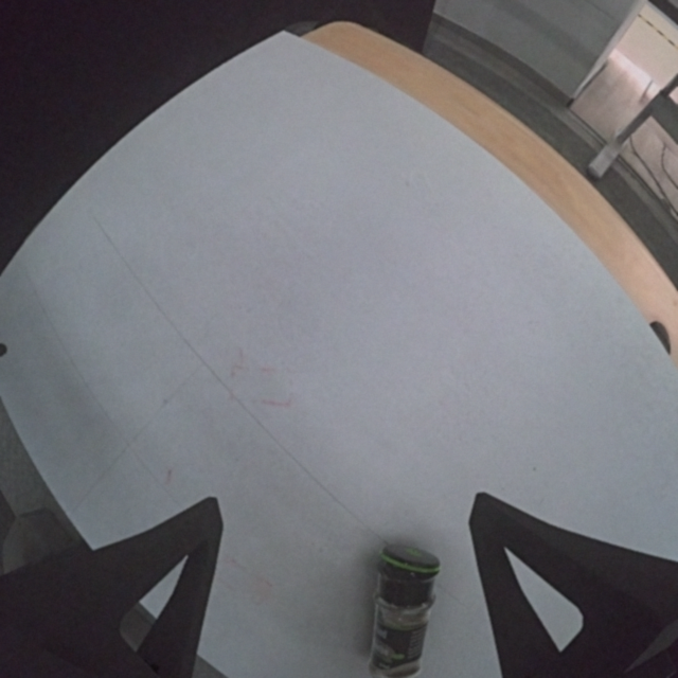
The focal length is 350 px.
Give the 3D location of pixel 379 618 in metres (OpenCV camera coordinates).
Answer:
(0.027, 0.183, 0.178)

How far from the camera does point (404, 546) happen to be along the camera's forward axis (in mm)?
206

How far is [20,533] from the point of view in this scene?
51.3 centimetres

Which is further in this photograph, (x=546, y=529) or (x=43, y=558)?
(x=43, y=558)

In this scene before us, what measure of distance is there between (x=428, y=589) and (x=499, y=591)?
0.13 m

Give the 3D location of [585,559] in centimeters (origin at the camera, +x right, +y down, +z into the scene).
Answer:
(4.8, 4.3, 4.6)

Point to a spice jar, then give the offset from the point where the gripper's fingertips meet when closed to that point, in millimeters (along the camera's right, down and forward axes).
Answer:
[405,641], offset (41, 140, 64)

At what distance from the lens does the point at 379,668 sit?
6.53 inches

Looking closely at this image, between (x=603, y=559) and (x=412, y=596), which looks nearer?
(x=603, y=559)

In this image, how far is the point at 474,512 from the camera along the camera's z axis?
9.8 cm

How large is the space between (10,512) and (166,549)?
5.490 feet

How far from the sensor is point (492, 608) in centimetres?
7.4

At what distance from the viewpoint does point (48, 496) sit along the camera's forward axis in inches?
25.98

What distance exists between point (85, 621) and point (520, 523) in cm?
9.4

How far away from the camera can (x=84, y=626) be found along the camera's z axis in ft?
0.11

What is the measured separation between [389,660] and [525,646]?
6.77 inches

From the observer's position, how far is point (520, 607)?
0.223 ft
